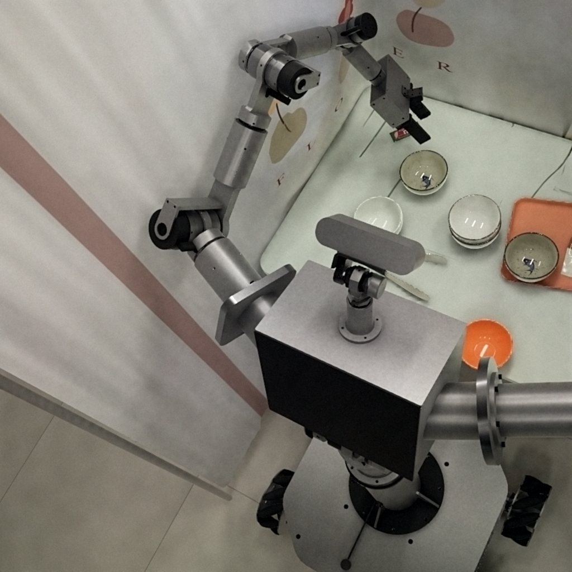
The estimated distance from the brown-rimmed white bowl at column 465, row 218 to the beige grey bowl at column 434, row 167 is 0.17 m.
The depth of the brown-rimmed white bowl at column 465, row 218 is 1.72 m.
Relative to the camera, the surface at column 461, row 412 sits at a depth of 1.13 m.
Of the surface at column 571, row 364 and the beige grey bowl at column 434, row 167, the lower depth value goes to the surface at column 571, row 364.
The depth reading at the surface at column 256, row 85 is 1.32 m.
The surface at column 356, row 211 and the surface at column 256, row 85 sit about 0.54 m from each other.
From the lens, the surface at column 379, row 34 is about 1.79 m away.
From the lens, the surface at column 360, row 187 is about 1.87 m away.
